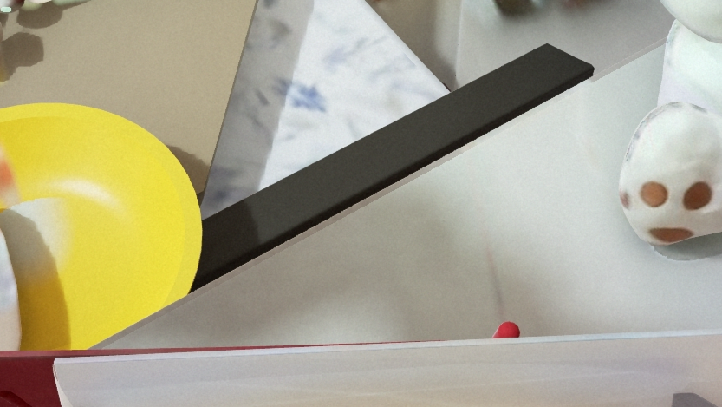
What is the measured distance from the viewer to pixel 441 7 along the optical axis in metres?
0.941

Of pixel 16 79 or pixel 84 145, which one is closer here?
pixel 84 145

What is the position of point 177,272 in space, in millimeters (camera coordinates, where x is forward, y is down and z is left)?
(530, 42, 110)

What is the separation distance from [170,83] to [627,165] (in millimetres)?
405

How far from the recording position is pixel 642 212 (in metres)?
0.373

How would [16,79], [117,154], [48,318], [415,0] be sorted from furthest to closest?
[415,0] > [16,79] > [117,154] > [48,318]

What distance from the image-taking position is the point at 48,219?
23.03 inches

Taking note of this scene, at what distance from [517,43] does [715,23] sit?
14.63 inches

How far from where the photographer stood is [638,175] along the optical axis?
1.176 ft

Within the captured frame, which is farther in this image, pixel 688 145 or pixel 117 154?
pixel 117 154

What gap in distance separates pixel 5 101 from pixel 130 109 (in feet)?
0.314

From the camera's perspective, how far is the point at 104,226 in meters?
0.585

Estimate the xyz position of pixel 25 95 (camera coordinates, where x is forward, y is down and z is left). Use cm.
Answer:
(66.9, -8.2, 25.3)

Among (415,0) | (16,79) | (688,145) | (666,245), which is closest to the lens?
(688,145)

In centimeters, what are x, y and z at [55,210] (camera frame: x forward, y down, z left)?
(58.9, 0.5, 20.3)

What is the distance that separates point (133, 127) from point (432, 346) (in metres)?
0.504

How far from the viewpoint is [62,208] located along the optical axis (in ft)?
1.936

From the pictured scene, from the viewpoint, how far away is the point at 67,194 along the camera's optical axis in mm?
595

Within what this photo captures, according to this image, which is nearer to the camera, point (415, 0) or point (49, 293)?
point (49, 293)

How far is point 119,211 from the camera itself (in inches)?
23.16

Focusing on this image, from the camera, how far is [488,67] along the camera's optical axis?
0.783 meters

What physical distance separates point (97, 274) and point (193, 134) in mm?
132

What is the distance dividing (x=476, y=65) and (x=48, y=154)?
1.272 feet
